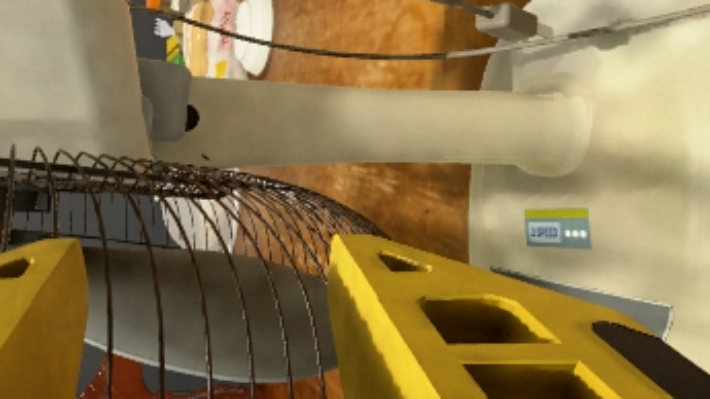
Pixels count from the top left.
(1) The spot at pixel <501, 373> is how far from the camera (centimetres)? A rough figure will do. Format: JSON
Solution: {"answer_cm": 7}
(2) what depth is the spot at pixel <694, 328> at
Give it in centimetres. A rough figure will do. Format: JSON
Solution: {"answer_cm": 35}
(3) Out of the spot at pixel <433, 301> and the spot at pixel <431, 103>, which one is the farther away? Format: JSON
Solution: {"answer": "spot at pixel <431, 103>"}
